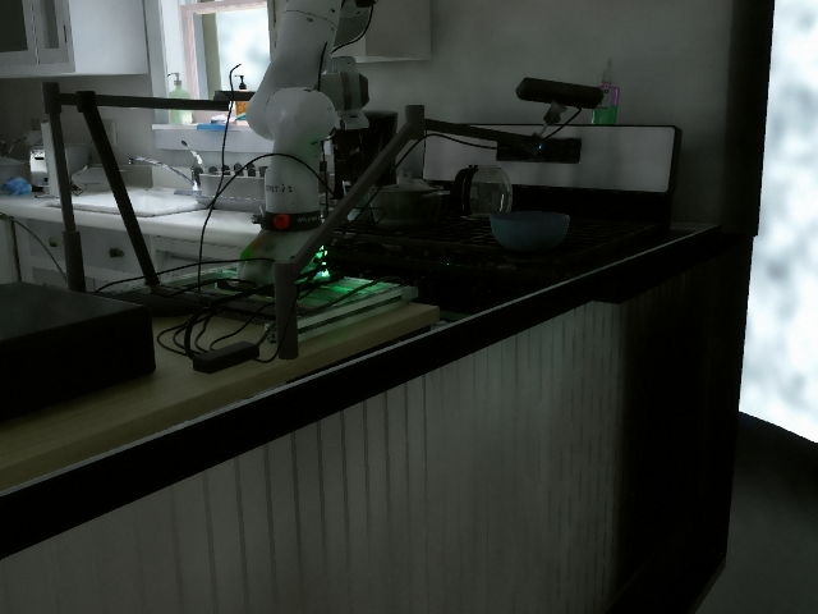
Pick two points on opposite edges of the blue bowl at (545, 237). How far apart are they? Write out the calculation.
Physical span ≈ 15.7 cm
Edge pixels: (492, 230), (567, 230)
Apparent span = 567 − 492 = 75 px
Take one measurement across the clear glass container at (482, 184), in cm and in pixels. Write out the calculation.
Physical span ≈ 14.3 cm
Edge pixels: (482, 165), (482, 219)
Apparent span = 219 − 165 = 54 px
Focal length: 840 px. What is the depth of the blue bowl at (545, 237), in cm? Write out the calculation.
Distance = focal length × physical span ÷ apparent span = 840 × 15.7 ÷ 75 = 175.8 cm
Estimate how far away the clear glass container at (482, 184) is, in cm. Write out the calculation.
Distance = focal length × physical span ÷ apparent span = 840 × 14.3 ÷ 54 = 222.4 cm
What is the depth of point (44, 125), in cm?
319.0
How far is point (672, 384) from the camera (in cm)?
206.4
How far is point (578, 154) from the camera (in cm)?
224.8
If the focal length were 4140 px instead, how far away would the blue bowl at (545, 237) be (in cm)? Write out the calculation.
Distance = focal length × physical span ÷ apparent span = 4140 × 15.7 ÷ 75 = 866.6 cm
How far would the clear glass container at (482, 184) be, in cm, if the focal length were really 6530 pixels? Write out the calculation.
Distance = focal length × physical span ÷ apparent span = 6530 × 14.3 ÷ 54 = 1729.2 cm
